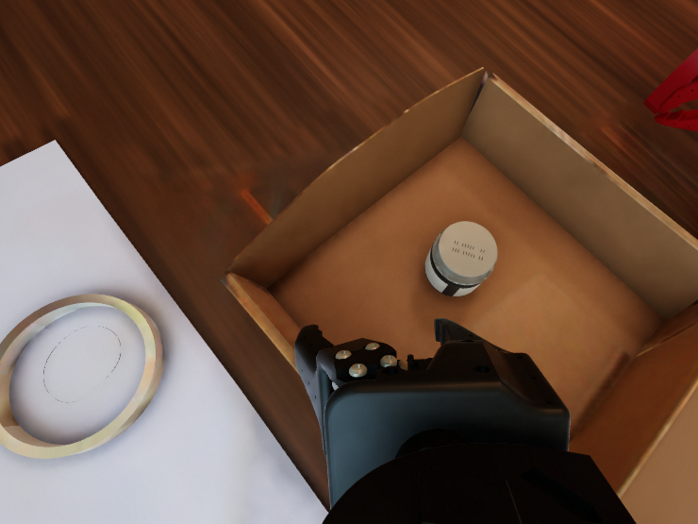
The Euclidean distance from the gripper fingertips to the lidded jar seen at (437, 283) is 2.5 inches.
The Euclidean distance from the gripper fingertips to the cream ring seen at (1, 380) is 9.4 inches.
The Euclidean distance from the gripper fingertips to pixel (324, 222) is 3.9 inches.
The Euclidean distance from the gripper fingertips to pixel (684, 340) is 7.0 inches.
